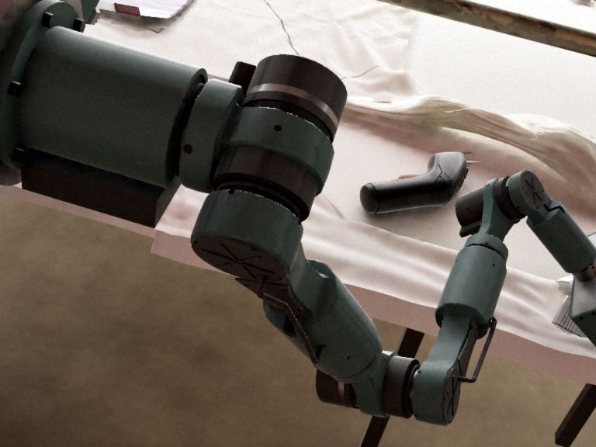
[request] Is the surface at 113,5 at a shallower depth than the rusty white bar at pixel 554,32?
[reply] No
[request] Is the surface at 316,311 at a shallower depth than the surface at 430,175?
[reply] Yes
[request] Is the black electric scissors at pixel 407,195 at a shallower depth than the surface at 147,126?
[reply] No
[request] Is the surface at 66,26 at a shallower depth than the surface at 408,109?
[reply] Yes
